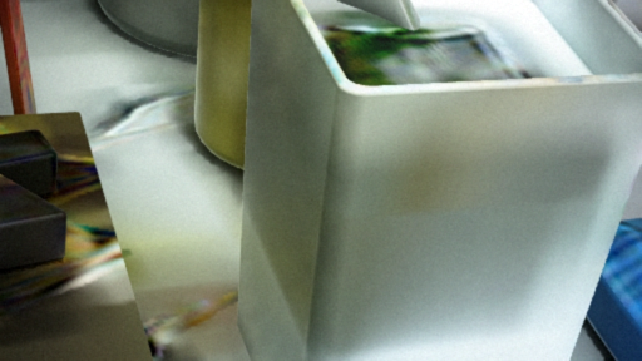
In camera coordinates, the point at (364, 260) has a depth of thirty-two centimetres.
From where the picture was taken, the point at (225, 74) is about forty-four centimetres away.
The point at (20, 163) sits thirty-seven centimetres from the camera.
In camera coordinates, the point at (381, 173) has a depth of thirty-one centimetres.
